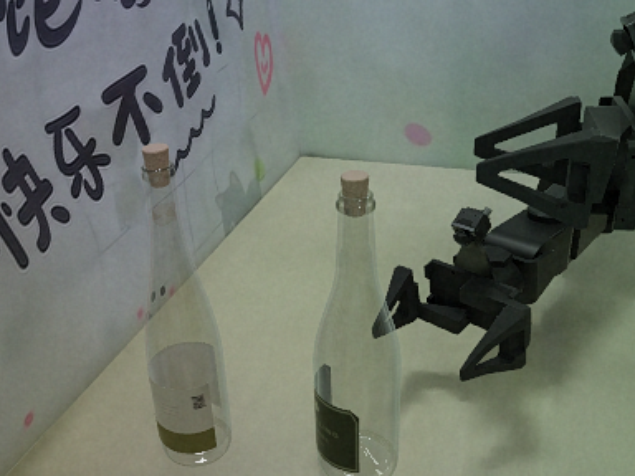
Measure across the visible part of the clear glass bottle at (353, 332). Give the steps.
Real size ~ 6.7 cm
Edges: (317, 332), (396, 332)
Apparent size = 396 - 317 = 79 px
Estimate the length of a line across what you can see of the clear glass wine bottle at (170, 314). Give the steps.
Real size ~ 6.2 cm
Edges: (145, 318), (213, 310)
Apparent size = sqrt((213 - 145)**2 + (318 - 310)**2) = 68 px
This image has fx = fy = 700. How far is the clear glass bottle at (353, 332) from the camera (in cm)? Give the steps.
Distance = focal length * real size / apparent size = 700 * 6.7 / 79 = 59.4 cm
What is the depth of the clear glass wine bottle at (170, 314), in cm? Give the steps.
Distance = focal length * real size / apparent size = 700 * 6.2 / 68 = 63.8 cm
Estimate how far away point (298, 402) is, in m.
0.78
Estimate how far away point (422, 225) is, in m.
1.12
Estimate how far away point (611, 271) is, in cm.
95.5
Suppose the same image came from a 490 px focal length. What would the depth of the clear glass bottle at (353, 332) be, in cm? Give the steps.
Distance = focal length * real size / apparent size = 490 * 6.7 / 79 = 41.6 cm
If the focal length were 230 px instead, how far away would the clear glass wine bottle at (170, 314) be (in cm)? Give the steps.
Distance = focal length * real size / apparent size = 230 * 6.2 / 68 = 21.0 cm
